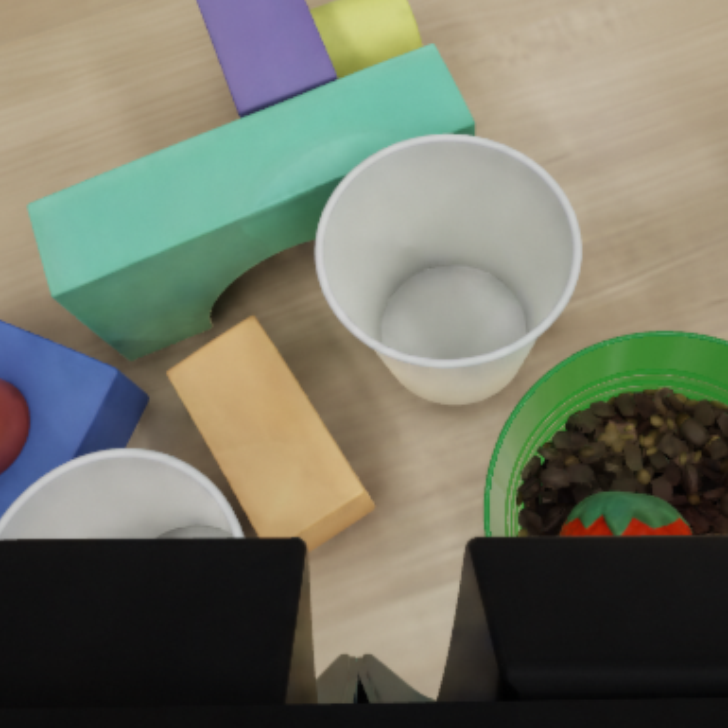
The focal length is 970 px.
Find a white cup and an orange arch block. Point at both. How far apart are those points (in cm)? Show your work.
White cup: at (469, 212), depth ≈ 34.4 cm
Orange arch block: at (235, 415), depth ≈ 33.4 cm
Difference across the image ≈ 10.8 cm
Depth difference = 34.4 - 33.4 = 1.0 cm
Straight-line distance = sqrt(difference across the image^2 + depth difference^2) = sqrt(10.8^2 + 1.0^2) = 10.8 cm
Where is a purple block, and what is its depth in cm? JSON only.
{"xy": [284, 55], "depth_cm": 34.1}
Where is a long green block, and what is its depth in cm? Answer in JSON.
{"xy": [180, 199], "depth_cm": 32.4}
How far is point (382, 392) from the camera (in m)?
0.372
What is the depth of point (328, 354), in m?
0.380
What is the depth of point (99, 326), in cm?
34.7
